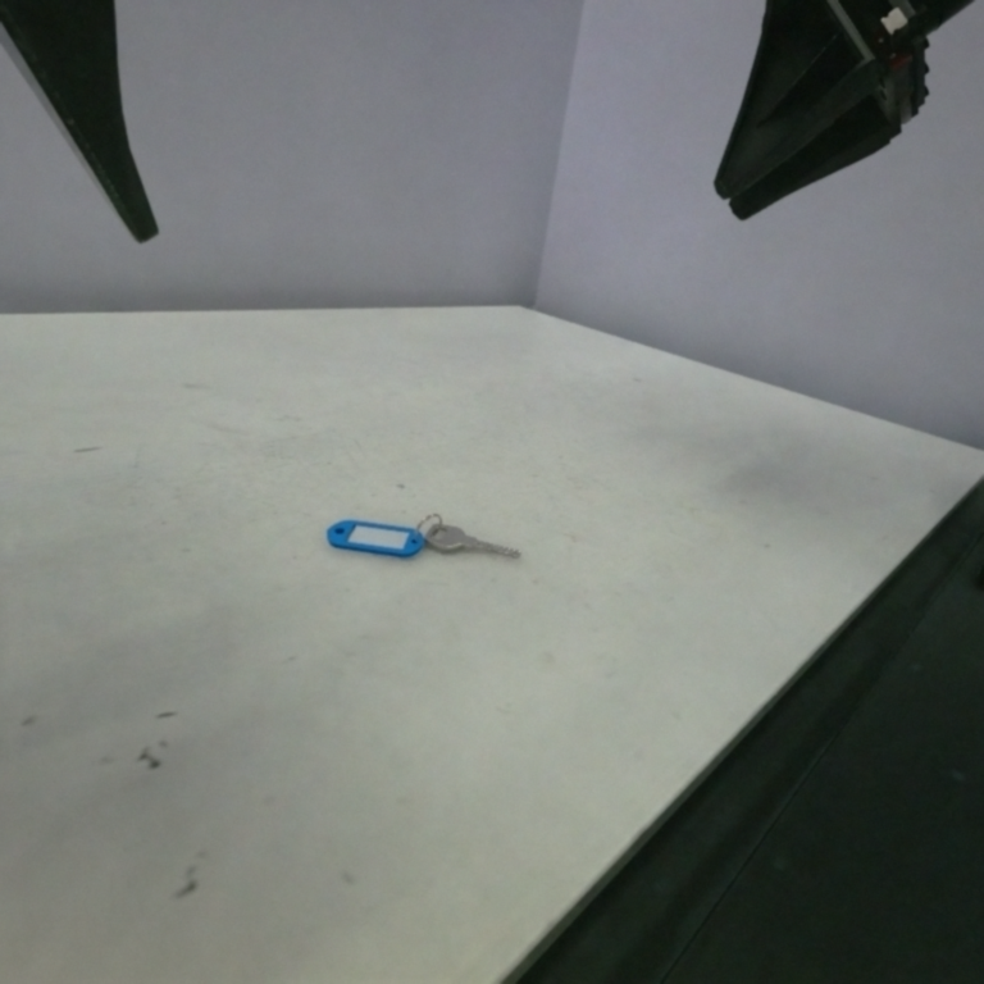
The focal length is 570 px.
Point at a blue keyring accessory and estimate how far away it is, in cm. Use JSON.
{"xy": [392, 543], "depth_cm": 28.6}
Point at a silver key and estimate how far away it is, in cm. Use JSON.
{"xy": [454, 537], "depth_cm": 29.9}
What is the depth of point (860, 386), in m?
0.709
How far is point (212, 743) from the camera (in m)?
0.180
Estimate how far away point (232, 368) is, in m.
0.505
